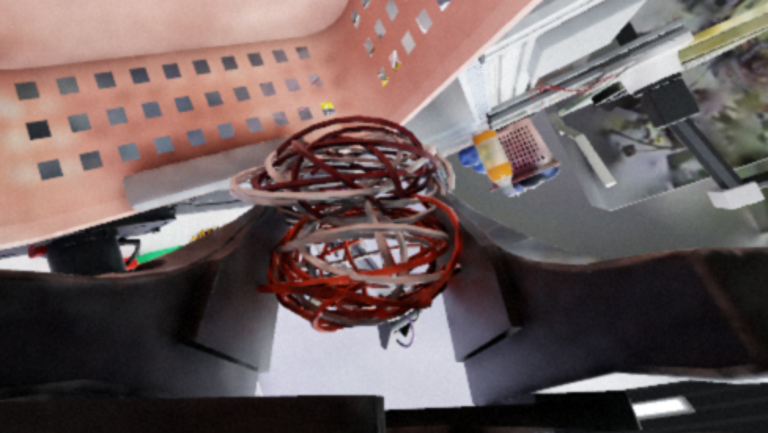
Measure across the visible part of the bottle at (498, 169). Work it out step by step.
Physical size ≈ 18.0 cm
Edges: (482, 132), (509, 193)
Size in the image = sqrt((509 - 482)^2 + (193 - 132)^2) = 67 px
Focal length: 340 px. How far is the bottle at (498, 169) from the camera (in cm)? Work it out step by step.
Distance = focal length * physical size / size in the image = 340 * 18.0 / 67 = 91.3 cm
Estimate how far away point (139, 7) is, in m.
0.154
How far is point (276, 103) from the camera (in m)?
0.206
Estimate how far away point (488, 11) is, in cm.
13.2
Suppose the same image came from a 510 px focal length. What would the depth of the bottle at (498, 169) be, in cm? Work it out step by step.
Distance = focal length * physical size / size in the image = 510 * 18.0 / 67 = 137.0 cm
